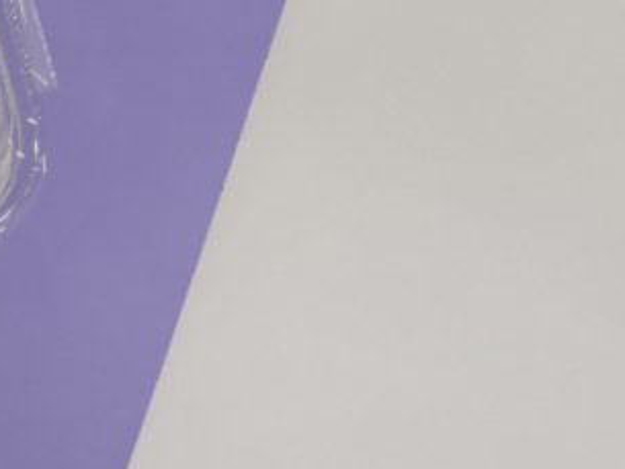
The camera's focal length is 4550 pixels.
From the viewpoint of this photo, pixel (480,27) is 1.57 m away.
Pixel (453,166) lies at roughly 1.54 m from the camera.
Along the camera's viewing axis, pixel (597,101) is 1.56 m out.
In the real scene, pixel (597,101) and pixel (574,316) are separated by 0.08 m, point to point.
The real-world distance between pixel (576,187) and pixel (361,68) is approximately 0.08 m.
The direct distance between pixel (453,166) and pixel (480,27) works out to 0.06 m.
